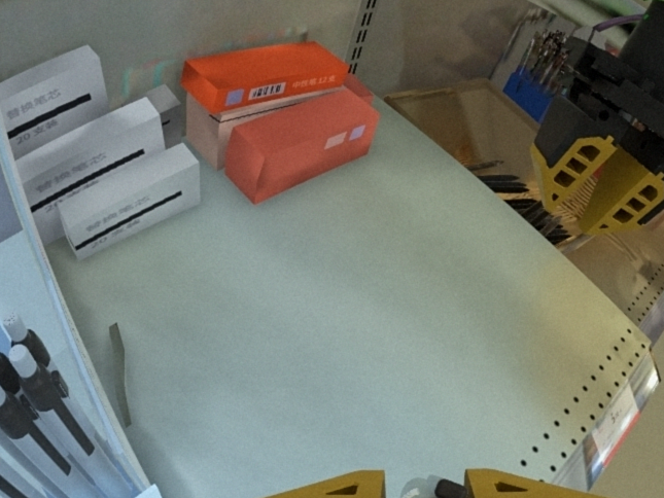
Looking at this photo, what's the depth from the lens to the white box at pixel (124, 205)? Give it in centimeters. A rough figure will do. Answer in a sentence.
The estimated depth of the white box at pixel (124, 205) from the camera is 43 cm.

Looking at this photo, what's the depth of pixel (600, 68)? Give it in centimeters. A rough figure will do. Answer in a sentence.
The estimated depth of pixel (600, 68) from the camera is 23 cm.

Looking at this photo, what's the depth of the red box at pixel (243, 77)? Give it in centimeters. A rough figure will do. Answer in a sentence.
The estimated depth of the red box at pixel (243, 77) from the camera is 48 cm.

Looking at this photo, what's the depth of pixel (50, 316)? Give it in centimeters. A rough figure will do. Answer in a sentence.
The estimated depth of pixel (50, 316) from the camera is 23 cm.

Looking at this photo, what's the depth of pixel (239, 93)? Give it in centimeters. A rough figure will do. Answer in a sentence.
The estimated depth of pixel (239, 93) from the camera is 48 cm.

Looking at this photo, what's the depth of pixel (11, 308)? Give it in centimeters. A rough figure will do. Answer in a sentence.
The estimated depth of pixel (11, 308) from the camera is 23 cm.

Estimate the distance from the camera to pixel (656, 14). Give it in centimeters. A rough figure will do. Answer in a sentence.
The estimated depth of pixel (656, 14) from the camera is 23 cm.

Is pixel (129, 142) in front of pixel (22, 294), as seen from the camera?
Nope

